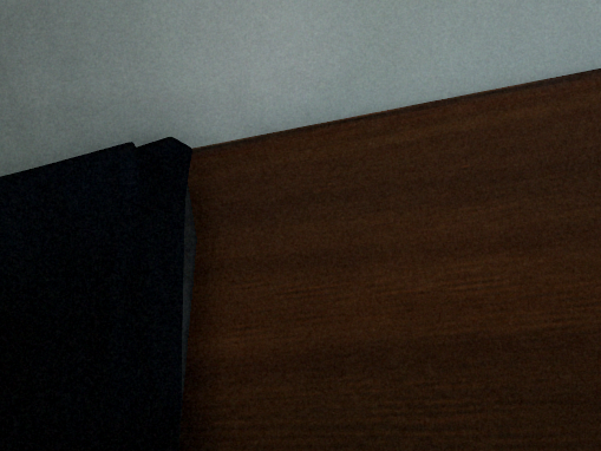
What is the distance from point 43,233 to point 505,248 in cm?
20.4

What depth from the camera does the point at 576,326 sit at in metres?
0.180

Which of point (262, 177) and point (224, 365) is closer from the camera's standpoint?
point (224, 365)

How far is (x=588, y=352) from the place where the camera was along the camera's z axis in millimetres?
173

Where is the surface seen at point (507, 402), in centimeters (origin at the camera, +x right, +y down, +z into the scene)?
(6.3, 5.7, 16.1)

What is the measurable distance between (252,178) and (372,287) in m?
0.095

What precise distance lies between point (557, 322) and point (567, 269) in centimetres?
2.5

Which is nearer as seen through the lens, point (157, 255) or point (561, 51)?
point (157, 255)

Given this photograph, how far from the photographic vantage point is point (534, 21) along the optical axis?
0.866ft

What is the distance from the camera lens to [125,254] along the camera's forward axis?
0.195 meters

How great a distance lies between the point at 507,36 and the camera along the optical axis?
0.267m

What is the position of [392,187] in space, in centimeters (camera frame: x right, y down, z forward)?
(3.9, -1.6, 23.9)

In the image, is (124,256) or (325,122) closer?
(124,256)

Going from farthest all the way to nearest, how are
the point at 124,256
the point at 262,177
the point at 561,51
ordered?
1. the point at 561,51
2. the point at 262,177
3. the point at 124,256

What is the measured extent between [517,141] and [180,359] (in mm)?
189

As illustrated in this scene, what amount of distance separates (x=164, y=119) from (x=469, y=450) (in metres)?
0.220

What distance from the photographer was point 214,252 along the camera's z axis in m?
0.220

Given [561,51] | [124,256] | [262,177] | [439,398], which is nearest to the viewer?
[439,398]

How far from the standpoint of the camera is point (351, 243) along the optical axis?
21.6 centimetres

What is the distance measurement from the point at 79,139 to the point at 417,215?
0.644ft

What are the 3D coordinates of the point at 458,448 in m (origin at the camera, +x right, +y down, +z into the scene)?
(0.046, 0.069, 0.151)

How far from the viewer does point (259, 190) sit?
24.8 cm

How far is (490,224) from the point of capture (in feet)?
0.710
